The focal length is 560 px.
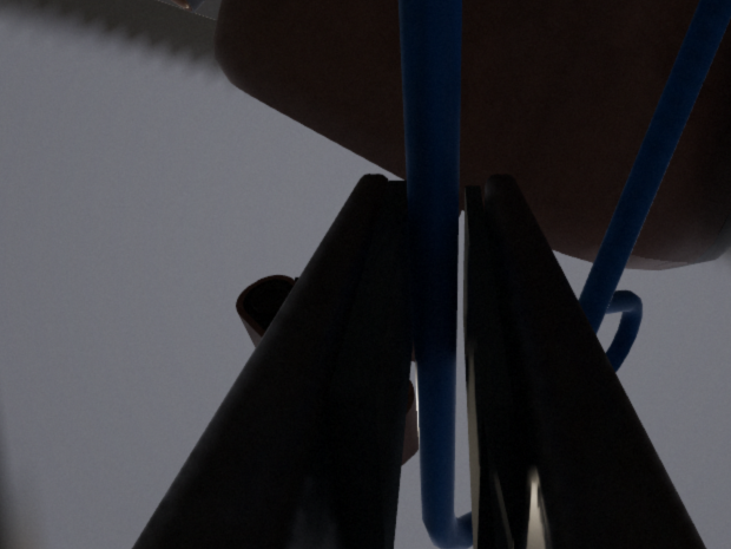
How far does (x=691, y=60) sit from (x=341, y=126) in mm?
187

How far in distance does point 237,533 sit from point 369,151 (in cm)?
23.1

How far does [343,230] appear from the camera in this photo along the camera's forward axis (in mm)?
58

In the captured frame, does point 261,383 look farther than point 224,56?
No

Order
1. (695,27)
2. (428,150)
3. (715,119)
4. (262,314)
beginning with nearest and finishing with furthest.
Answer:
(428,150), (695,27), (715,119), (262,314)

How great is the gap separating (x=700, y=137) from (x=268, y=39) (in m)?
0.213

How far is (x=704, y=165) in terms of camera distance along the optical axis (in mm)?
189

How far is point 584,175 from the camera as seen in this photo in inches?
7.19

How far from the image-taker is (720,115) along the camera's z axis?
180 mm

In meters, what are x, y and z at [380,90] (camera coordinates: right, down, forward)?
(0.007, -0.078, 0.234)

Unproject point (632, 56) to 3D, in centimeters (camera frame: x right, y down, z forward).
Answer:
(8.6, -7.1, 16.9)

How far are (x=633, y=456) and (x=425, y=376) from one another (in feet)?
0.144

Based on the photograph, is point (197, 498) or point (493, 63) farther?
point (493, 63)

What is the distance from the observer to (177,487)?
0.103ft

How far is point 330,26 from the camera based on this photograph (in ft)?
0.841

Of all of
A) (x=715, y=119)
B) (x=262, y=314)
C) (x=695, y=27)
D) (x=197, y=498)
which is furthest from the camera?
(x=262, y=314)

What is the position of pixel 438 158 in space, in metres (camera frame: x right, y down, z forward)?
(0.007, -0.011, 0.053)

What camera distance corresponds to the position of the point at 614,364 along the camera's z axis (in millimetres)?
124

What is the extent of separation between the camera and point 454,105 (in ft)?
0.166

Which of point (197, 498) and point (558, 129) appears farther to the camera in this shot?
point (558, 129)

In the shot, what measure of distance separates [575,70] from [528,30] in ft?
0.074

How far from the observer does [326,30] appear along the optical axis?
25.9 cm
